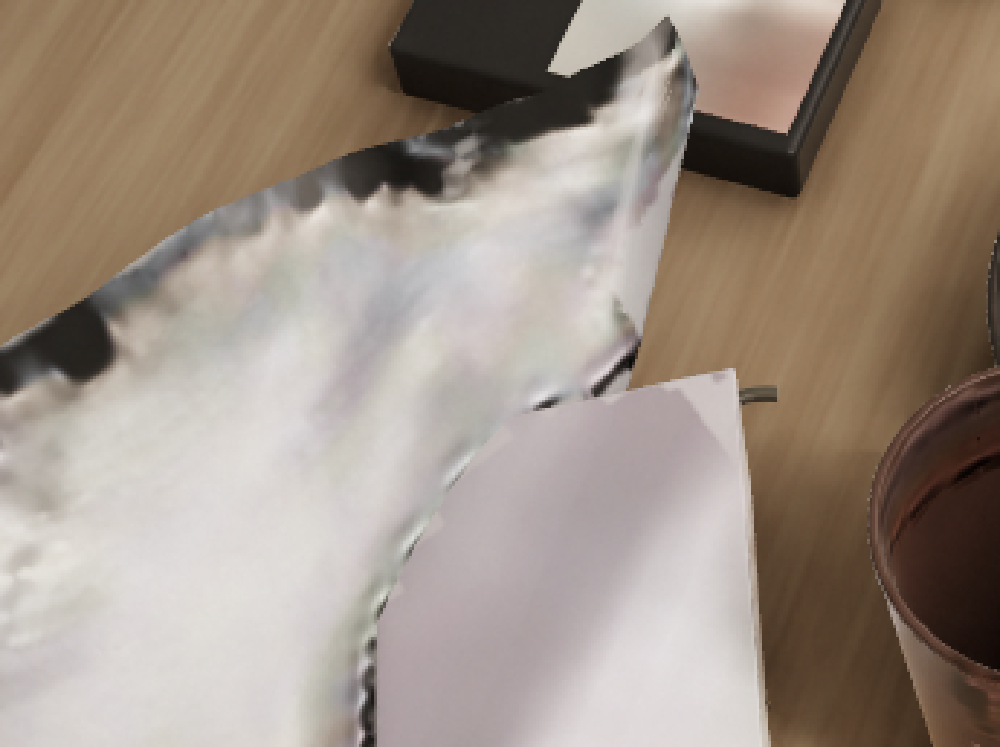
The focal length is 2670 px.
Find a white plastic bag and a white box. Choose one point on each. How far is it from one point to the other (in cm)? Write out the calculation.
White plastic bag: at (213, 499), depth ~ 69.0 cm
White box: at (505, 725), depth ~ 68.9 cm
Difference in the image plane ~ 9.6 cm
Depth difference = 69.0 - 68.9 = 0.1 cm
Total distance = sqrt(difference in the image plane**2 + depth difference**2) = sqrt(9.6**2 + 0.1**2) = 9.6 cm
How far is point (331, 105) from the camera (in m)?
0.866
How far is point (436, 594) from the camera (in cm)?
70.7
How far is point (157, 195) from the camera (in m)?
0.852
